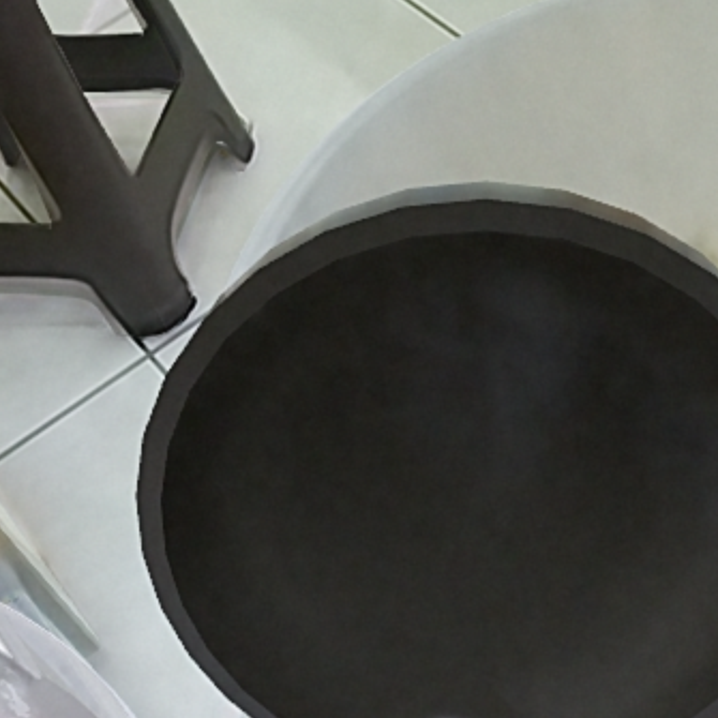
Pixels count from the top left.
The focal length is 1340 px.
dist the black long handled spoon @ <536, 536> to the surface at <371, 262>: 2.5 centimetres.
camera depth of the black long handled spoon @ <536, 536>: 8.7 centimetres.
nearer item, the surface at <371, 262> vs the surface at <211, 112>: The surface at <371, 262>.
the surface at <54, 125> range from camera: 146.7 centimetres.
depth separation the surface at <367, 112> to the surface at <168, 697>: 83.6 centimetres.
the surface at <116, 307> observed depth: 163.9 centimetres.
